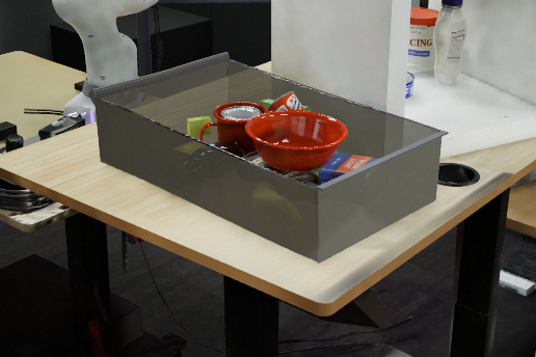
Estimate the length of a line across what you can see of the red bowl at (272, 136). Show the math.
Physical span ≈ 13.6 cm
Edge pixels: (253, 140), (343, 140)
Apparent span = 343 - 253 = 90 px
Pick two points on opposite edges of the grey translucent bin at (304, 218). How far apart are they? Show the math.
Physical span ≈ 55.5 cm
Edge pixels: (90, 92), (417, 209)
Apparent span = √((417 - 90)² + (209 - 92)²) = 347 px
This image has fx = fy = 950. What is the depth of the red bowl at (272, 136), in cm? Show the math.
Distance = focal length · physical span / apparent span = 950 · 13.6 / 90 = 143.6 cm
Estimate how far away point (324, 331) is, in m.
2.957
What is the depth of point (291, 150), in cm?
140.5
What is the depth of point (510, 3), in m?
1.766
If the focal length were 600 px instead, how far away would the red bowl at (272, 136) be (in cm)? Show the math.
Distance = focal length · physical span / apparent span = 600 · 13.6 / 90 = 90.7 cm
